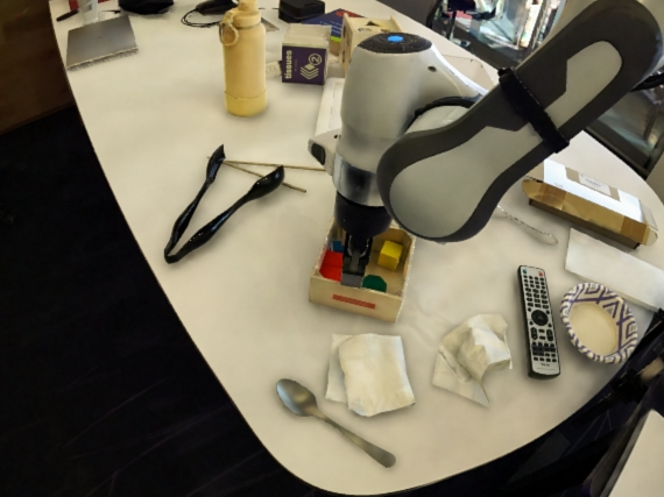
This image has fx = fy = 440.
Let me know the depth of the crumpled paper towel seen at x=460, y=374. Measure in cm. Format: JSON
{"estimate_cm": 58.3}

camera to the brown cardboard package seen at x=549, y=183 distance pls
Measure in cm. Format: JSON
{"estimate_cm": 77.8}

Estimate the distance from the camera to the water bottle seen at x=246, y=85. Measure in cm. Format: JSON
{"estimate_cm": 88.2}

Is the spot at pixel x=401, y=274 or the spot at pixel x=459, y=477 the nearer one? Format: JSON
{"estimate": "spot at pixel x=401, y=274"}

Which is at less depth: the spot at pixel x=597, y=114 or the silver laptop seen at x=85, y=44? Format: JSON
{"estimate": "spot at pixel x=597, y=114"}

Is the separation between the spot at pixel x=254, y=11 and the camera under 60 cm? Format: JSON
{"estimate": false}

